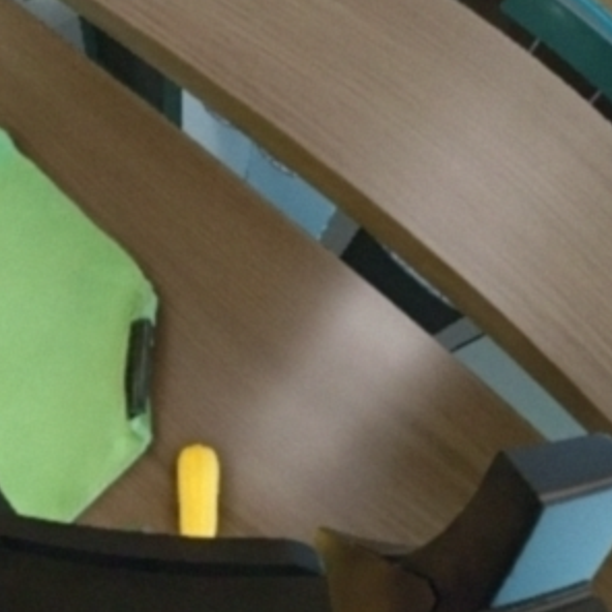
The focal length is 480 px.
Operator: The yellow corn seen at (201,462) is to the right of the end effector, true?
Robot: No.
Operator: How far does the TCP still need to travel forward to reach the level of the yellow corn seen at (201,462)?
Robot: ~2.0 inches.
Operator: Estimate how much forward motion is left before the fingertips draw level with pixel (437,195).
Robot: ~0.9 inches.
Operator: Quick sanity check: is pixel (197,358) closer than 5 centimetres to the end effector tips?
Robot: No.
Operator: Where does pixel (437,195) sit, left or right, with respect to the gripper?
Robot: Right.
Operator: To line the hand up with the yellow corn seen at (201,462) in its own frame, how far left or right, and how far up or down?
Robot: Left 0.6 inches, down 0.4 inches.
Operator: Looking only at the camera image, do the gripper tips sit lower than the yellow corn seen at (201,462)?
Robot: Yes.
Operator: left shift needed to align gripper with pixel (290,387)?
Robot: No.
